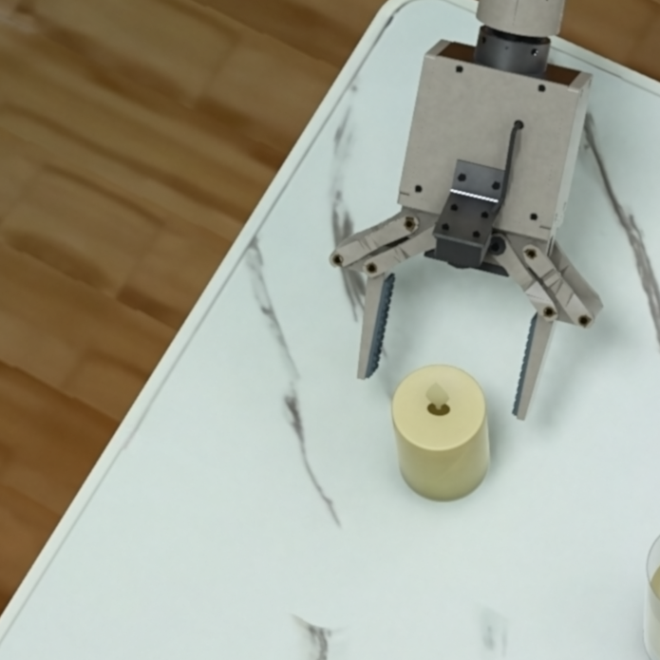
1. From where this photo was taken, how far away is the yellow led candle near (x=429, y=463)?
Roughly 1.76m
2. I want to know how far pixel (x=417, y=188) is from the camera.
Roughly 1.73m
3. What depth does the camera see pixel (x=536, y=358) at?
Roughly 1.75m
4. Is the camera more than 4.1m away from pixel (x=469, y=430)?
No
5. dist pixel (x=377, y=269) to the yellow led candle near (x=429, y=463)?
Roughly 0.10m
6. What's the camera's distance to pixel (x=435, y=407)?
Roughly 1.75m
